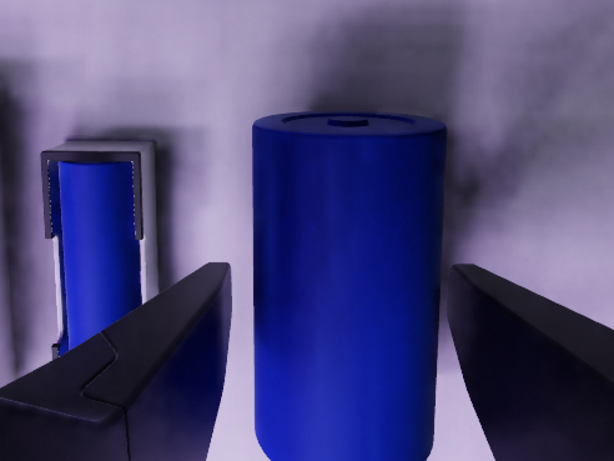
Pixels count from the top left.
**Which one's nearer, the thick blue cylinder located at x=346, y=420 or the point at x=578, y=310?**
The thick blue cylinder located at x=346, y=420 is closest.

**quick check: the point at x=321, y=241 or the point at x=122, y=44 closer to cam?**
Closer: the point at x=321, y=241

**Tell me how far it is between the thick blue cylinder located at x=346, y=420 and the point at x=204, y=146. Roughly is fine.**
My estimate is 6 centimeters.

